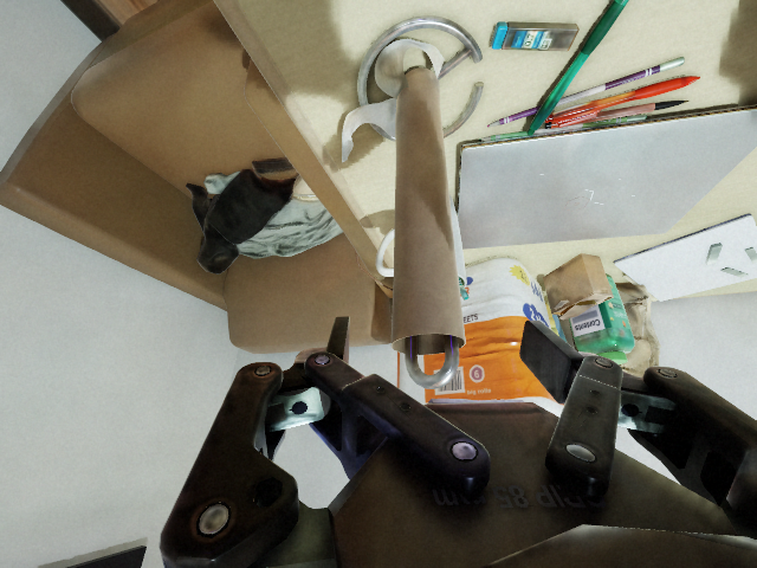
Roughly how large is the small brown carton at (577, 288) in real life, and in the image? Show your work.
Actual size ≈ 10.7 cm
Edges: (564, 262), (587, 309)
Apparent size = sqrt((587 - 564)^2 + (309 - 262)^2) = 52 px
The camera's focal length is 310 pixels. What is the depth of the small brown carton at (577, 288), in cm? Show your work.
Depth = focal length * actual size / apparent size = 310 * 10.7 / 52 = 63.8 cm
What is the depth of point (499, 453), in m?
0.075
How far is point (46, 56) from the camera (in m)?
0.772
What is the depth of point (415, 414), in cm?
7.7
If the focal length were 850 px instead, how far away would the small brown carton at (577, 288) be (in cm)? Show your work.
Depth = focal length * actual size / apparent size = 850 * 10.7 / 52 = 174.9 cm
